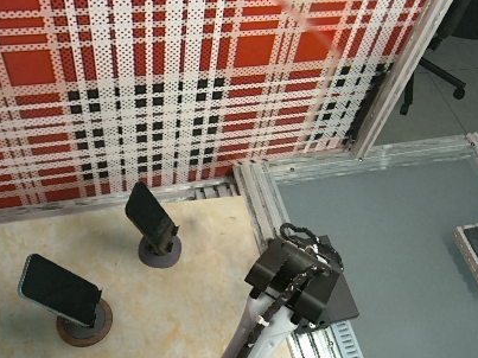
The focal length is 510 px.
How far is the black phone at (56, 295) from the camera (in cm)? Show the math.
Real span ≈ 7.2 cm
Endpoints: (50, 310), (68, 270)
Apparent span = √((68 - 50)² + (310 - 270)²) = 44 px
Depth = focal length × real span / apparent span = 510 × 7.2 / 44 = 83.5 cm
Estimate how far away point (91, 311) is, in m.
0.85
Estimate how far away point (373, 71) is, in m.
1.04
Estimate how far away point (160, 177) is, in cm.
113.3
